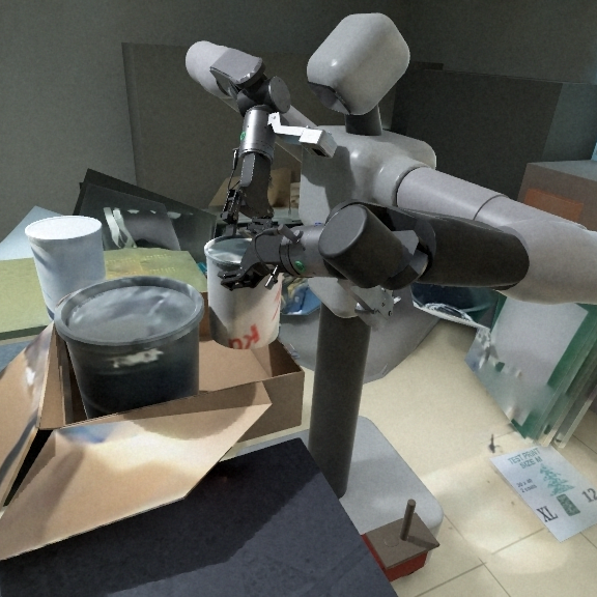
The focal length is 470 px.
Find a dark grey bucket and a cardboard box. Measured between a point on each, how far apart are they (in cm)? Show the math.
Dark grey bucket: at (152, 332), depth ≈ 61.7 cm
Cardboard box: at (179, 455), depth ≈ 57.9 cm
Gap in the image plane ≈ 15.7 cm
Depth gap = 61.7 - 57.9 = 3.8 cm
Straight-line distance = sqrt(gap in the image plane^2 + depth gap^2) = sqrt(15.7^2 + 3.8^2) = 16.2 cm
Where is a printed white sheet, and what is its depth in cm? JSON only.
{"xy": [563, 513], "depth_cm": 167.1}
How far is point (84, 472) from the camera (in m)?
0.548
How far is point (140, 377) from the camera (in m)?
0.605
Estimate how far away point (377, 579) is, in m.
0.546
